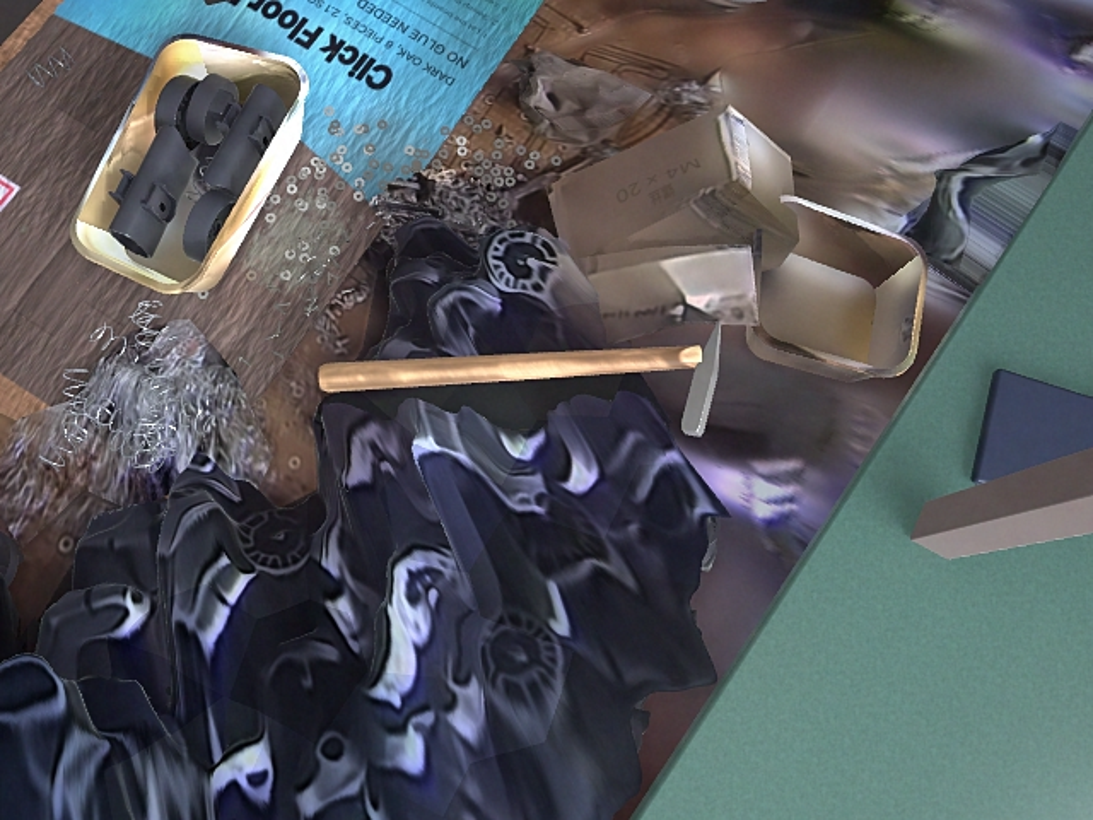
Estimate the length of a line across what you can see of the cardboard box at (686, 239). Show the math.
Real size ~ 19.5 cm
Opposite edges: (590, 283), (793, 191)
Size in the image = sqrt((793 - 590)**2 + (283 - 191)**2) = 223 px
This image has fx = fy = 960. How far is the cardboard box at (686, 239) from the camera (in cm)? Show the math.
Distance = focal length * real size / size in the image = 960 * 19.5 / 223 = 83.9 cm
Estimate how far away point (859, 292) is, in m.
0.882
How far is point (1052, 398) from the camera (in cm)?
78.6
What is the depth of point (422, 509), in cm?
77.0
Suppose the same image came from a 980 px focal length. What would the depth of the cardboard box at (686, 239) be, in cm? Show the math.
Distance = focal length * real size / size in the image = 980 * 19.5 / 223 = 85.7 cm
